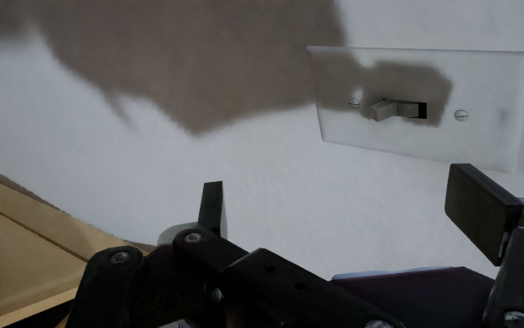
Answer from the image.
Only counting the approach direction, the small grey lever @ x=383, y=111 is forward of the fingertip plane by 0.065 m.
Right now, pixel x=435, y=34 is 0.095 m from the gripper tips.
Aligning the fingers with the small grey lever @ x=383, y=111, as seen in the wrist camera, takes a vertical move of 0.012 m up.
